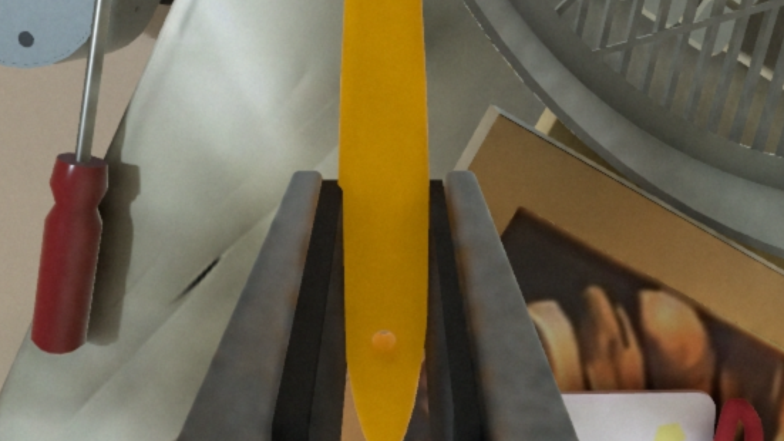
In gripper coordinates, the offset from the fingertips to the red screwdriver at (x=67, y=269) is 5 inches to the left, 3 inches down and 6 inches forward.
